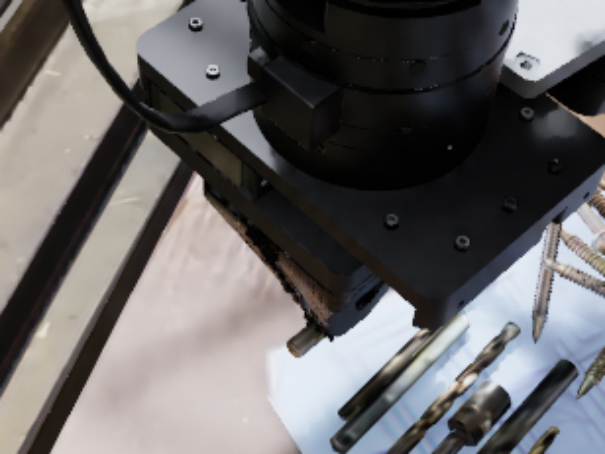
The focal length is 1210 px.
What is the depth value of point (99, 173), in cm? Answer in JSON.
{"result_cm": 59.2}
Quick one: point (570, 152) or point (550, 329), which is farther out from the camera? Answer in JSON.
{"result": "point (550, 329)"}
From point (99, 173), how far is point (120, 396), in cm? Answer in JSON.
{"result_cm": 19.8}
how far behind point (319, 276), depth-wise, is point (120, 396), in cm? Answer in JSON.
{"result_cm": 13.3}
How much distance separates the camera from point (285, 81), in cm? Answer in JSON.
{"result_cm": 24.4}
From where this photo was taken, how far away is point (442, 252), in cm? Answer in JSON.
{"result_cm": 26.2}
